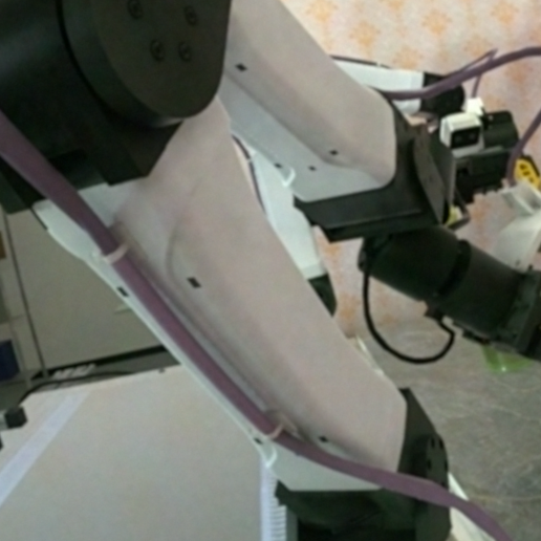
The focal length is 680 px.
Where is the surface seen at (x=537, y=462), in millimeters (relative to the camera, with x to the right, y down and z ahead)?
(218, 169, 531)

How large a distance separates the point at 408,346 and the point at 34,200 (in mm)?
848

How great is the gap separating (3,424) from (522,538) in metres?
0.874

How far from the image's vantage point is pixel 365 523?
0.336m

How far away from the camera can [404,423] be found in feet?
1.070

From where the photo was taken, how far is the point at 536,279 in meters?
0.444

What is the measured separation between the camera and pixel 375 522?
13.08 inches

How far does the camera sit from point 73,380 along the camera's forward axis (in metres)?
1.305

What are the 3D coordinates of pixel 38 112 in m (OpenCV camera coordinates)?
(-0.068, -0.042, 0.184)

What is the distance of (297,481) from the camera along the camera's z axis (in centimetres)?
32.2

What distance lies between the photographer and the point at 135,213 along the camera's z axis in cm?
20.7

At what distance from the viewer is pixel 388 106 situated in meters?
0.377

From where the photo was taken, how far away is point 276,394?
268mm

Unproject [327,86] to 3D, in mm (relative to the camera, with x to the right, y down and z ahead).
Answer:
(27, -90, 324)
